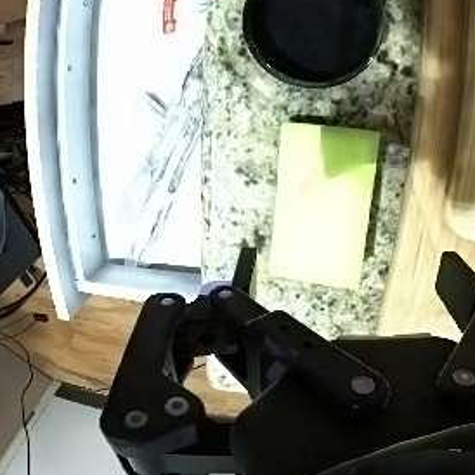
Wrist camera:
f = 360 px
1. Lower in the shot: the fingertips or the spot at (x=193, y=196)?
the fingertips
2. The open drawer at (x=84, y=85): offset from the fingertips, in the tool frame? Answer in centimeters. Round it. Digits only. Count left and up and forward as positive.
(27, 10, 22)
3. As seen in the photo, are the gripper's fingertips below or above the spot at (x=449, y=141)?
below
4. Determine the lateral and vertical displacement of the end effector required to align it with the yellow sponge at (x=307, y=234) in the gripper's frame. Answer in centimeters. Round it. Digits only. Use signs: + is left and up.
(2, -2)
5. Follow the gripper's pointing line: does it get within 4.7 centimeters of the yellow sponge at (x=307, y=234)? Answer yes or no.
yes
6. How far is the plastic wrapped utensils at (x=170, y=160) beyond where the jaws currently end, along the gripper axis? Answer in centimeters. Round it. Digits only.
21
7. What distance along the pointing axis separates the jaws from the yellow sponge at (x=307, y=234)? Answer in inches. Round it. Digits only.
3
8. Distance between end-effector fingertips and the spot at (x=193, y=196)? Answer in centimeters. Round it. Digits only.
27
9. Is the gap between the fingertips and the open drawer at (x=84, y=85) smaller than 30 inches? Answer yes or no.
yes
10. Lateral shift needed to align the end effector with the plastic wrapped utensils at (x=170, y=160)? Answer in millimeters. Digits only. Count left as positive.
159
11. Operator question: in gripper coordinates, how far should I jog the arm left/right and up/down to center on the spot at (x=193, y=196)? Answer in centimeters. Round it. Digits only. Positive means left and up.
(14, -4)
